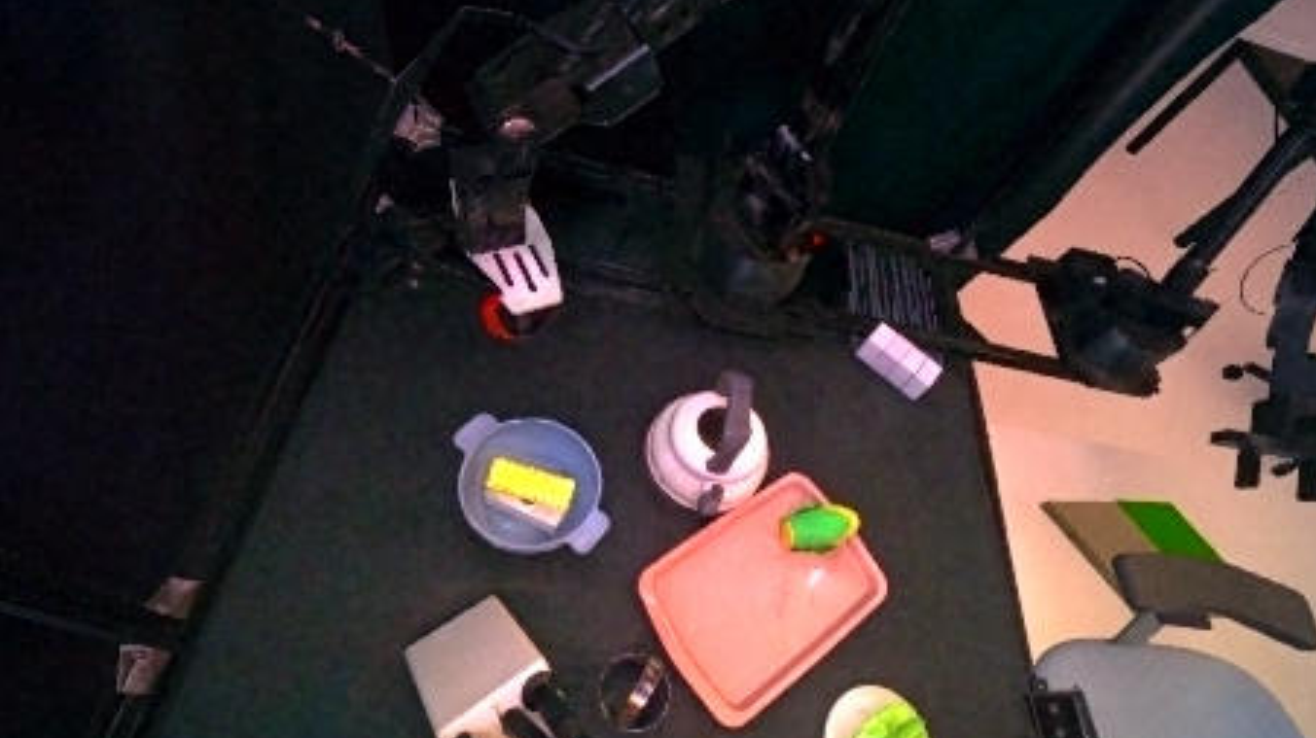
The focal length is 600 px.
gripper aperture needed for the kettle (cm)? about 12 cm
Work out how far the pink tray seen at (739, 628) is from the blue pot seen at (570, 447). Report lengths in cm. about 23 cm
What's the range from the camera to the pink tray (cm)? about 55 cm
